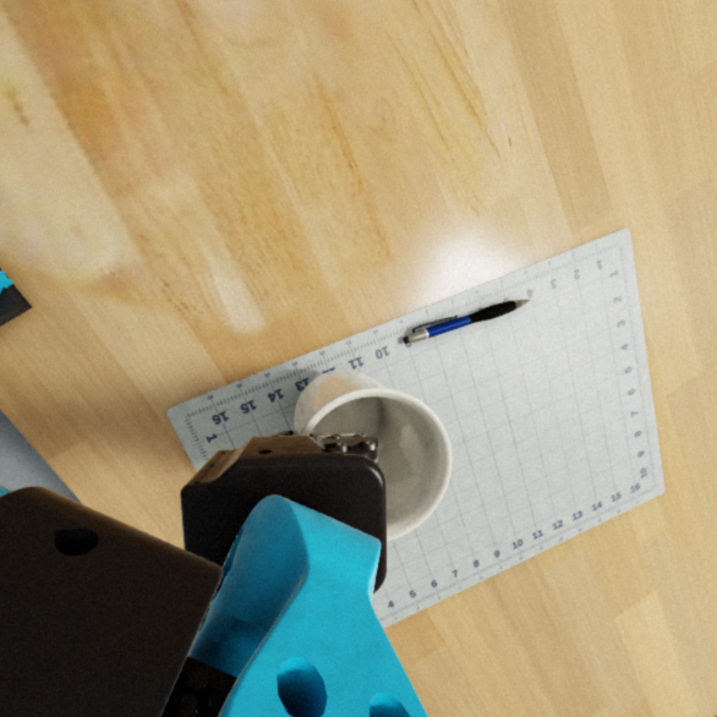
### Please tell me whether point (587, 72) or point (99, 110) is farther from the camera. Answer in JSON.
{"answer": "point (587, 72)"}

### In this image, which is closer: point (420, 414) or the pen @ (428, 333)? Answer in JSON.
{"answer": "point (420, 414)"}

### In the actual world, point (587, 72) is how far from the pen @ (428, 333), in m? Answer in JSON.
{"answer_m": 0.26}

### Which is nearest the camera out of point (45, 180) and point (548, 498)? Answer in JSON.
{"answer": "point (45, 180)"}

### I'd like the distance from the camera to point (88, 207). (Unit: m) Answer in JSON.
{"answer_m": 0.20}

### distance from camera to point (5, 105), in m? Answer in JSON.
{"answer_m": 0.18}

